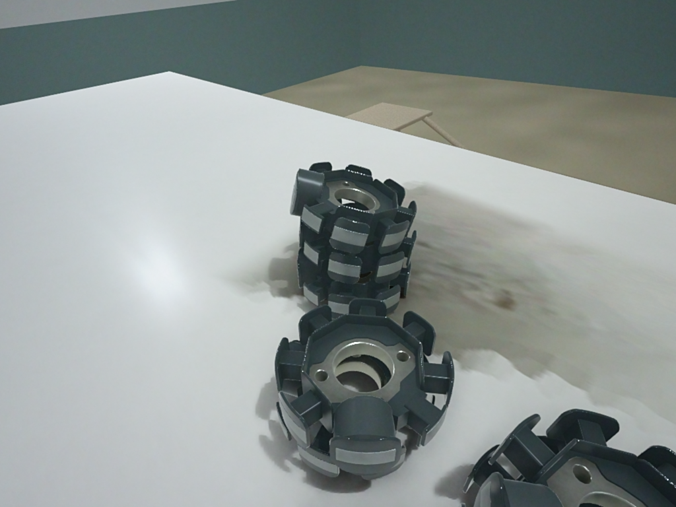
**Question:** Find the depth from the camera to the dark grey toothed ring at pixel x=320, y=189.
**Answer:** Approx. 0.248 m

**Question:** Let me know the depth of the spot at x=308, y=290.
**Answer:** Approx. 0.268 m

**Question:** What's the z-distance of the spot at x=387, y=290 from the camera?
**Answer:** Approx. 0.257 m

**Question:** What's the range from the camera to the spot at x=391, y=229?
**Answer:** Approx. 0.234 m

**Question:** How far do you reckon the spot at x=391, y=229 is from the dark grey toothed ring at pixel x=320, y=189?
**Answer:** Approx. 0.053 m

